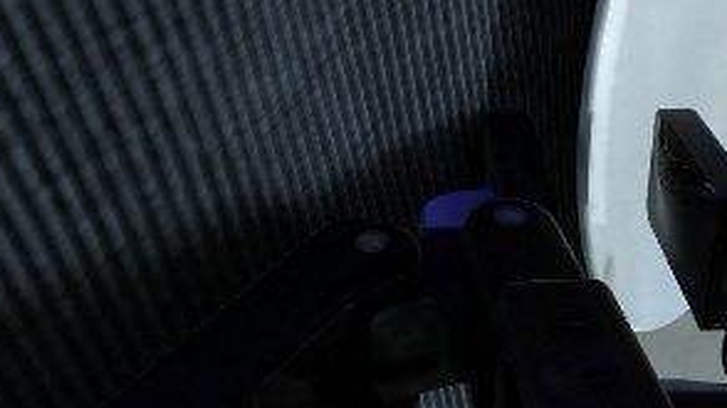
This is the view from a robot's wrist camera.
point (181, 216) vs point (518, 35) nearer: point (181, 216)
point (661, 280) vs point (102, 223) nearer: point (102, 223)
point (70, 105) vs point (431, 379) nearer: point (70, 105)
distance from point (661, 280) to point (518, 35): 8.8 cm
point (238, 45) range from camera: 11.2 cm
